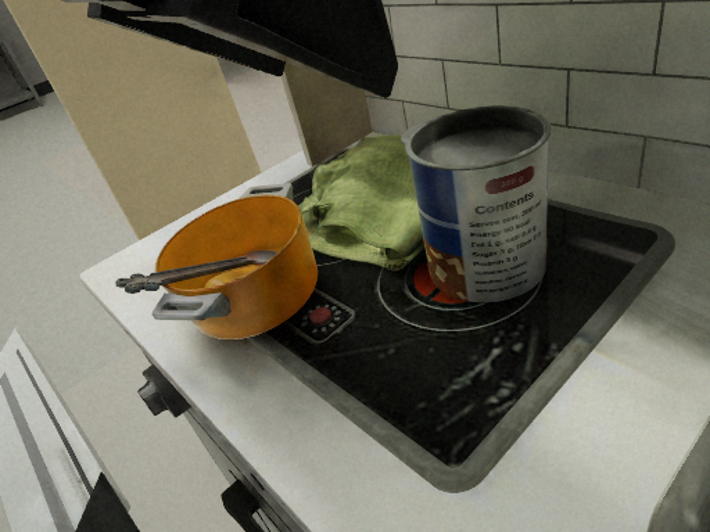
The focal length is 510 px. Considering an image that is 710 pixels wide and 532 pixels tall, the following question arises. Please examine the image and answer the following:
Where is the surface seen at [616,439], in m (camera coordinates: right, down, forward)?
(0.099, 0.066, 0.195)

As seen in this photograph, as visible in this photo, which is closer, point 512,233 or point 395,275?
point 512,233

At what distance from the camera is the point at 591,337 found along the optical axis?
0.760ft

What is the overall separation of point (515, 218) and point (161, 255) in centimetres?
19.2

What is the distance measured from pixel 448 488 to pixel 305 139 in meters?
0.321

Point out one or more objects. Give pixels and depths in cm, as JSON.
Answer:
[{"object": "blue can", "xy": [479, 265], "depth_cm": 24.8}, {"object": "grey utensil", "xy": [146, 284], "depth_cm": 25.2}]

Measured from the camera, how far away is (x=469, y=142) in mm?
261

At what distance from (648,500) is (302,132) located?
0.353 m

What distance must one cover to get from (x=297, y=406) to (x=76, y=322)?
5.142ft

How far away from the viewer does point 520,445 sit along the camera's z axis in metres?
0.202

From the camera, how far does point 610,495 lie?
0.180 m

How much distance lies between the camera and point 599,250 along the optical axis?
277 millimetres

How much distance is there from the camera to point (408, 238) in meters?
0.288

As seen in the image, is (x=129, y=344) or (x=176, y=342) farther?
(x=129, y=344)

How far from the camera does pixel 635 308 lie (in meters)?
0.245

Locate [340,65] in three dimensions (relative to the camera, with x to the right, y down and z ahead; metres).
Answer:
(-0.005, -0.064, 0.165)

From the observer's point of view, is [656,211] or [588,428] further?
[656,211]

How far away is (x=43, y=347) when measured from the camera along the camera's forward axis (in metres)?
1.505
